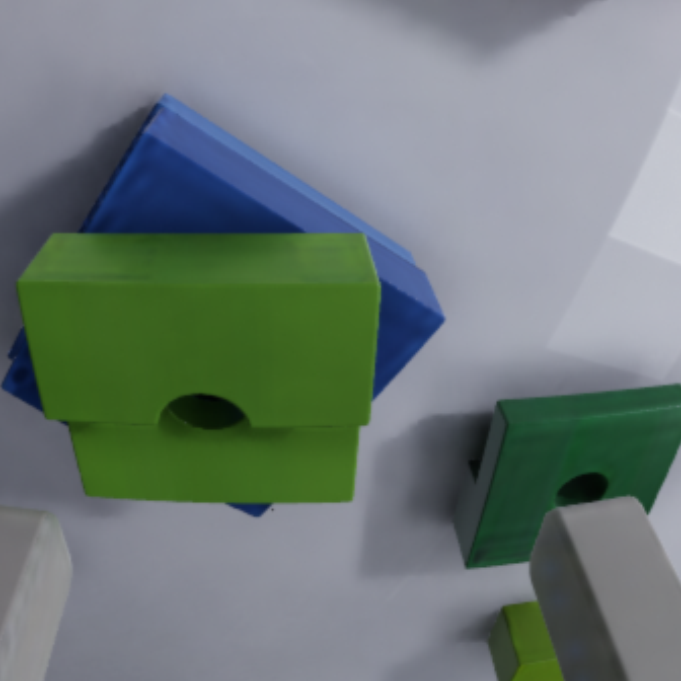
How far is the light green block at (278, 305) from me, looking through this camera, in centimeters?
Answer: 10.3 cm
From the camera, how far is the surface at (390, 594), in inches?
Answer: 9.1 in
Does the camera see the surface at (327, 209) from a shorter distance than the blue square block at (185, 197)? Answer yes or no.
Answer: no
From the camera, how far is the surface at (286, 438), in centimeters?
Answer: 13.2 cm
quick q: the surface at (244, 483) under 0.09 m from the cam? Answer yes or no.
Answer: no
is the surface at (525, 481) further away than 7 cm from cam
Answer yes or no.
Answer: yes
